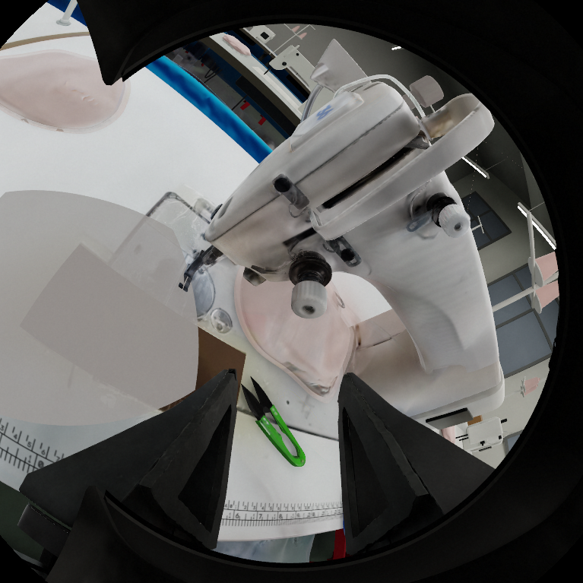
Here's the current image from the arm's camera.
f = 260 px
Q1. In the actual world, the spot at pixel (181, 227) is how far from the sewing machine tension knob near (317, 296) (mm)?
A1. 190 millimetres

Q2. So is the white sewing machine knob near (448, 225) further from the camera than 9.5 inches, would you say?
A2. No

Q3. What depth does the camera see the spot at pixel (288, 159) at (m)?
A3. 0.116 metres

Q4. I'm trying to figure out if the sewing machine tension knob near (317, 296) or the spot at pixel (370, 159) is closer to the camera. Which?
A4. The spot at pixel (370, 159)

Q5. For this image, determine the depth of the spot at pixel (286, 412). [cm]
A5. 25.5 centimetres

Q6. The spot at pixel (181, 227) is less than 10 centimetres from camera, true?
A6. No

